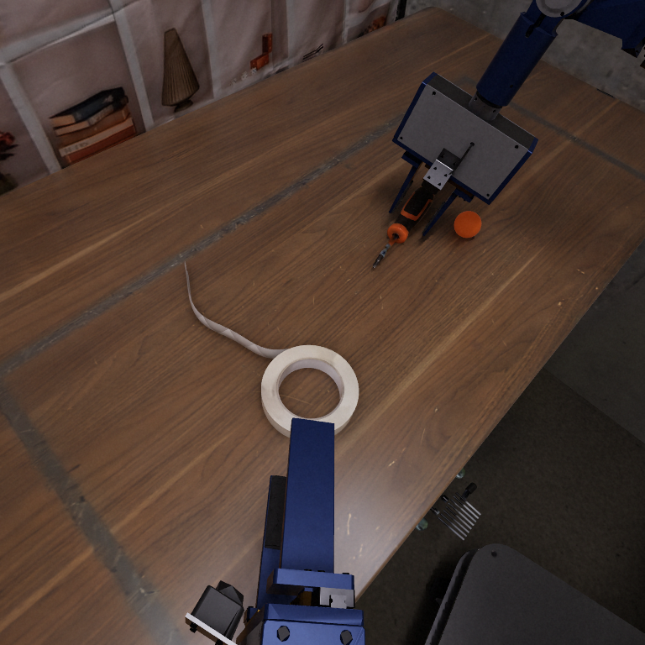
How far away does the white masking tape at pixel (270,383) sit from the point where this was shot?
53.7 cm.
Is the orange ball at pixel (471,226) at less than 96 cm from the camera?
Yes.
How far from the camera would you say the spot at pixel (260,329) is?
60.3 cm.
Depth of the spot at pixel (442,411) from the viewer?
56.5 cm.
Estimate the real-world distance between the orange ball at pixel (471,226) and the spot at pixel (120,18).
58.9 cm.
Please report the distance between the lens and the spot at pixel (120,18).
63.8 cm.
